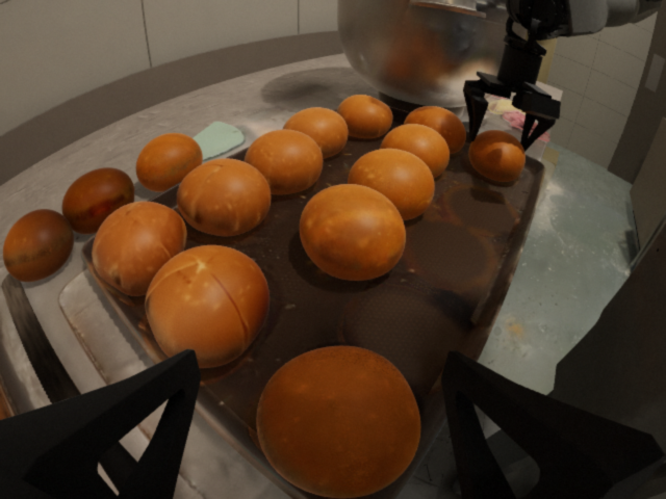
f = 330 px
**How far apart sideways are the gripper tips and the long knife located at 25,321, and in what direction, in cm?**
Left: 31.7 centimetres.

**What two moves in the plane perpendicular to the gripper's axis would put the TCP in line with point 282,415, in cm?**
Left: 2.2 centimetres and down: 6.0 centimetres.

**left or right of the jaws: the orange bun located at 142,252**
Left.

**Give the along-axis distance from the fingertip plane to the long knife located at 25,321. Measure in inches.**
4.1 inches.

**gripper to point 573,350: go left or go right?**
Right.

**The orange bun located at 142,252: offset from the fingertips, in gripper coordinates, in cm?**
Left: 15.8 centimetres, down: 1.7 centimetres and forward: 14.6 centimetres.

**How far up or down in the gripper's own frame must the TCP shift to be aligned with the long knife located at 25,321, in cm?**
Down: 7.9 centimetres.

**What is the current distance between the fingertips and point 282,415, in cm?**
6.9 centimetres.

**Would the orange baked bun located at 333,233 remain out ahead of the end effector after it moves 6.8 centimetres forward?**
Yes.

